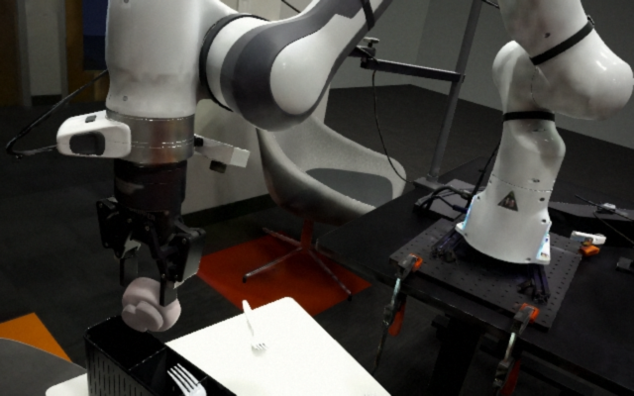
Operator: The pale pink tableware at (x=151, y=311) is how far from the camera? Use cm.
Robot: 57.8
Operator: Which of the two, the grey lounge chair at (x=348, y=169) or the white fork at (x=202, y=391), is further from the camera?
Robot: grey lounge chair
Operator: Quick check: how far is the white fork at (x=202, y=391) from the spot at pixel (x=198, y=233)? Use cm.
Robot: 18.7
Operator: Distance of the spot at pixel (x=426, y=253) from the lens? Use cm.
Robot: 100.8
Operator: Taking the spot at pixel (x=198, y=233) as the reference, how far behind it is the spot at pixel (x=456, y=246) in depth? Use cm.
Robot: 52.4
